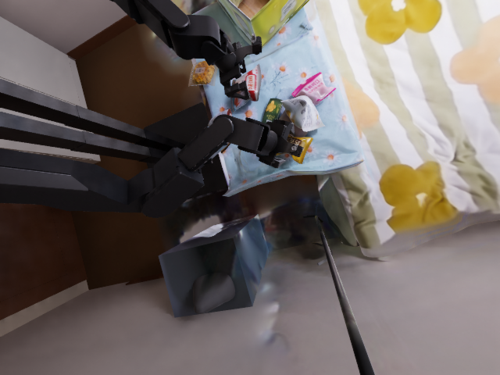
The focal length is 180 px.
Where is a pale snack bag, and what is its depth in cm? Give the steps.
Pixel: (304, 112)
Endpoints: (294, 97), (311, 130)
Size in pixels = √((311 − 294)² + (130 − 97)²) = 37 px
Real size ≈ 10.5 cm
Depth = focal length × real size / size in pixels = 180 × 10.5 / 37 = 51.1 cm
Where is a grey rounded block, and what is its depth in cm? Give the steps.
Pixel: (213, 294)
Endpoints: (193, 298), (233, 284)
Size in pixels = √((233 − 193)² + (298 − 284)²) = 42 px
Real size ≈ 16.8 cm
Depth = focal length × real size / size in pixels = 180 × 16.8 / 42 = 72.0 cm
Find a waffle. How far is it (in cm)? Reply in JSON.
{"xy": [201, 73], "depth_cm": 62.9}
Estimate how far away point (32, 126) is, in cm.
47.8
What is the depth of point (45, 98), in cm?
52.5
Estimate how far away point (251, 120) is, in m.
0.40
